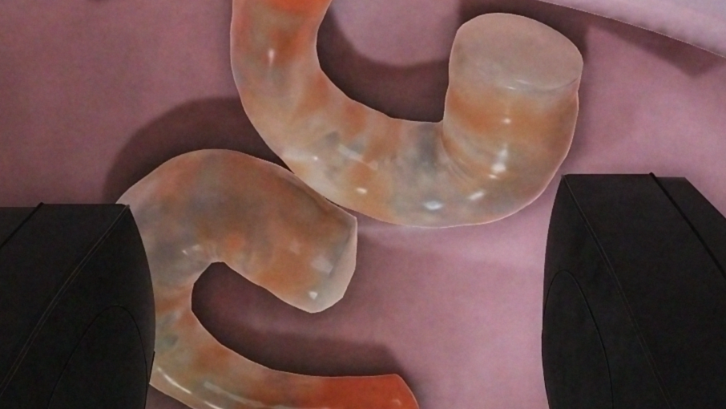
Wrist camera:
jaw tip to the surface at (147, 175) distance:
5 centimetres
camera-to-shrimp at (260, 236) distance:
13 centimetres
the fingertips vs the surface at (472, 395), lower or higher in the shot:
higher
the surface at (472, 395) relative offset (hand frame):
right: 2 centimetres / down: 5 centimetres / forward: 3 centimetres
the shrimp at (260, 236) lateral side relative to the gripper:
left
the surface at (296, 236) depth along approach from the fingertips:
2 centimetres
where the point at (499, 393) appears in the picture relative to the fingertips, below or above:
below
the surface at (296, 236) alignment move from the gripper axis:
left: 1 centimetre / down: 1 centimetre
